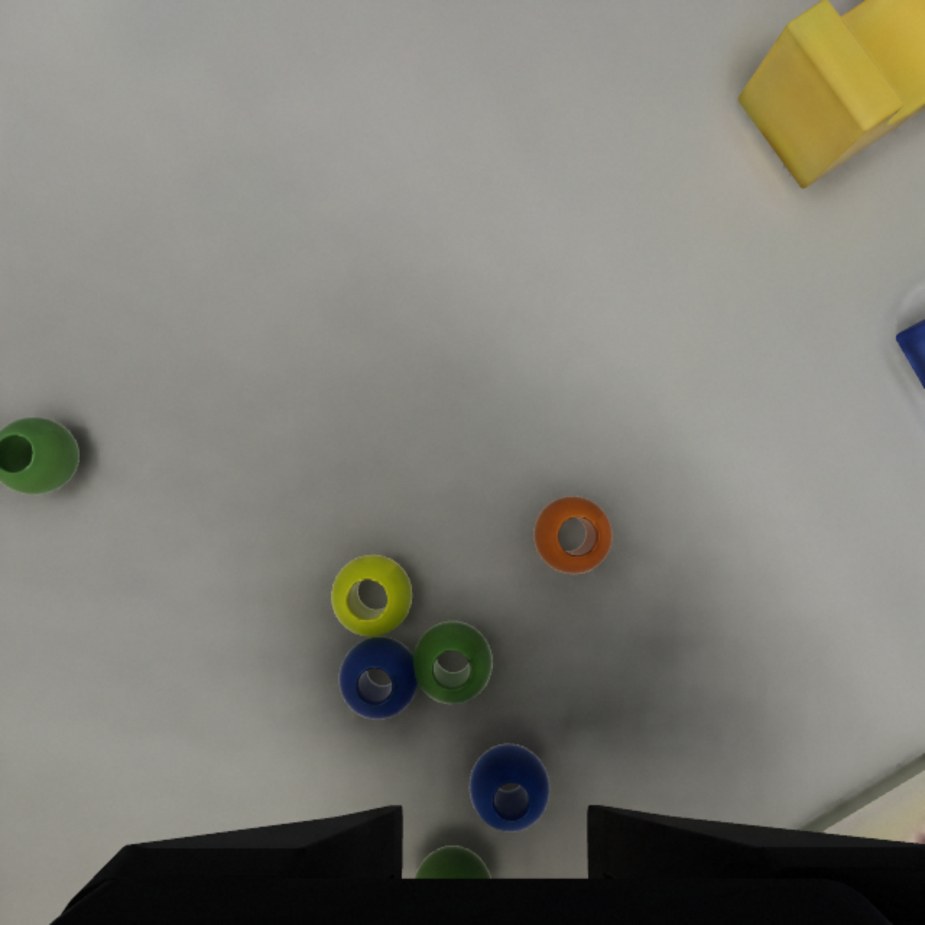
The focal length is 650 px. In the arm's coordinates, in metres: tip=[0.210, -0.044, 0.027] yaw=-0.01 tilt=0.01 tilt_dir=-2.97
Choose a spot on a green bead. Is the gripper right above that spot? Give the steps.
Green bead: at (470, 685)
Going straight down, the gripper lands at: (491, 797)
Error right in the picture ≈ -0.004 m
Error up in the picture ≈ 0.024 m
Picture right, in the arm's axes = (cos(yaw), sin(yaw)) = (cos(-0.01), sin(-0.01)) = (1.000, -0.010)
Picture up, in the arm's axes = (-sin(yaw), cos(yaw)) = (0.010, 1.000)
Move = error right × picture right + error up × picture up = -0.004 × (1.000, -0.010) + 0.024 × (0.010, 1.000) = (-0.004, 0.024) m
Target = tip + move = (0.210, -0.044) + (-0.004, 0.024) = (0.206, -0.020) m
Length of the move = √((-0.004)² + 0.024²) = 0.024 m
Lined up (within 0.02 m)? 0.024 ≥ 0.02, so no
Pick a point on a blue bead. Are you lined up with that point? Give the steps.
Blue bead: at (528, 808)
Going straight down, the gripper lands at: (491, 797)
Error right in the picture ≈ 0.009 m
Error up in the picture ≈ -0.003 m
Picture right, in the arm's axes = (cos(yaw), sin(yaw)) = (cos(-0.01), sin(-0.01)) = (1.000, -0.010)
Picture up, in the arm's axes = (-sin(yaw), cos(yaw)) = (0.010, 1.000)
Move = error right × picture right + error up × picture up = 0.009 × (1.000, -0.010) + (-0.003) × (0.010, 1.000) = (0.009, -0.003) m
Target = tip + move = (0.210, -0.044) + (0.009, -0.003) = (0.219, -0.047) m
Length of the move = √(0.009² + (-0.003)²) = 0.009 m
Lined up (within 0.02 m)? 0.009 < 0.02, so yes
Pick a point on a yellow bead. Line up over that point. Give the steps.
Yellow bead: at (382, 573)
Going straight down, the gripper lands at: (491, 797)
Error right in the picture ≈ -0.024 m
Error up in the picture ≈ 0.050 m
Picture right, in the arm's axes = (cos(yaw), sin(yaw)) = (cos(-0.01), sin(-0.01)) = (1.000, -0.010)
Picture up, in the arm's axes = (-sin(yaw), cos(yaw)) = (0.010, 1.000)
Move = error right × picture right + error up × picture up = -0.024 × (1.000, -0.010) + 0.050 × (0.010, 1.000) = (-0.024, 0.050) m
Target = tip + move = (0.210, -0.044) + (-0.024, 0.050) = (0.186, 0.006) m
Length of the move = √((-0.024)² + 0.050²) = 0.055 m
Lined up to begin with (within 0.02 m)? 0.055 ≥ 0.02, so no
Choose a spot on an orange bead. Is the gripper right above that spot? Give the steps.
Orange bead: at (583, 557)
Going straight down, the gripper lands at: (491, 797)
Error right in the picture ≈ 0.021 m
Error up in the picture ≈ 0.053 m
Picture right, in the arm's axes = (cos(yaw), sin(yaw)) = (cos(-0.01), sin(-0.01)) = (1.000, -0.010)
Picture up, in the arm's axes = (-sin(yaw), cos(yaw)) = (0.010, 1.000)
Move = error right × picture right + error up × picture up = 0.021 × (1.000, -0.010) + 0.053 × (0.010, 1.000) = (0.022, 0.053) m
Target = tip + move = (0.210, -0.044) + (0.022, 0.053) = (0.232, 0.009) m
Length of the move = √(0.022² + 0.053²) = 0.057 m
Lined up (within 0.02 m)? 0.057 ≥ 0.02, so no
